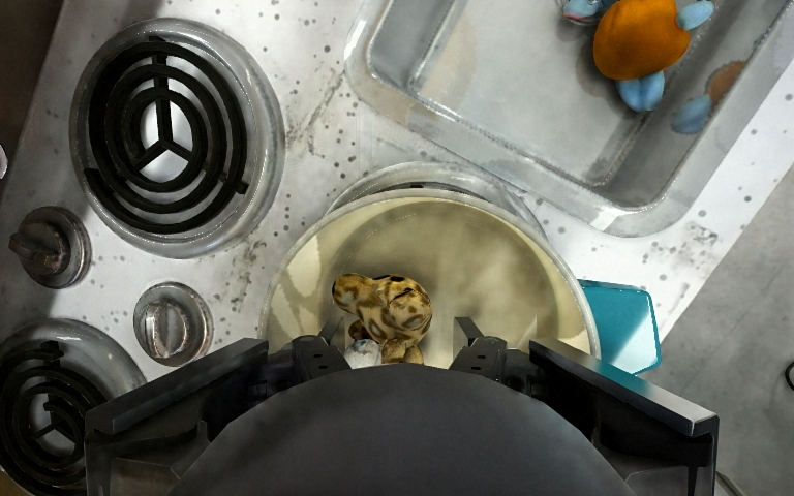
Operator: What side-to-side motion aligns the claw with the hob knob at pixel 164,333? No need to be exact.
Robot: From here, 0.14 m to the left.
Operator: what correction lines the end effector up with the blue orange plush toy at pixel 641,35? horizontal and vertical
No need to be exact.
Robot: 0.12 m to the right and 0.15 m up, roughly.
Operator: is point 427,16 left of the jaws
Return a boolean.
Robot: False
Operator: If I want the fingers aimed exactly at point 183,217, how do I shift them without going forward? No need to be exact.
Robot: The move is 0.12 m to the left and 0.06 m up.
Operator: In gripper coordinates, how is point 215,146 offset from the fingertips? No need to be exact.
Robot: Approximately 0.10 m to the left, 0.09 m up and 0.03 m forward.
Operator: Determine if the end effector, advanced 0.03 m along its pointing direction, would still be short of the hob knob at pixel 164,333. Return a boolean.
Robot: True
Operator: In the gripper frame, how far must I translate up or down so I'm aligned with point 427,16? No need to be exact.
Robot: You need 0.18 m up.
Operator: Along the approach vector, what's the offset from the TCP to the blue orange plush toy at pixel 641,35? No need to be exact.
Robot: 0.03 m ahead.
